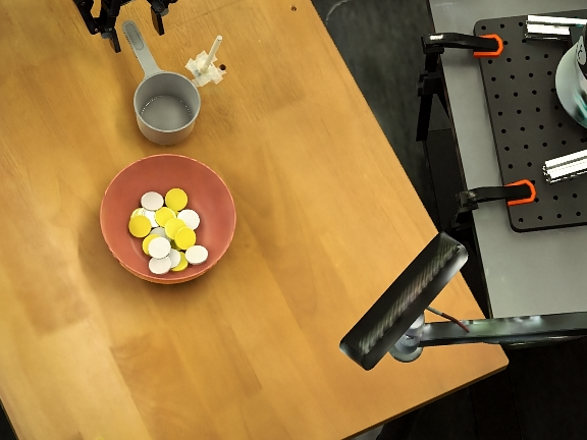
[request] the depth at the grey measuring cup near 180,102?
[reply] 2.89 m
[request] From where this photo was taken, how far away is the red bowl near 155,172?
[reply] 2.81 m
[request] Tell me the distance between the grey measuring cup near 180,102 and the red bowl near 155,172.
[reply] 0.12 m
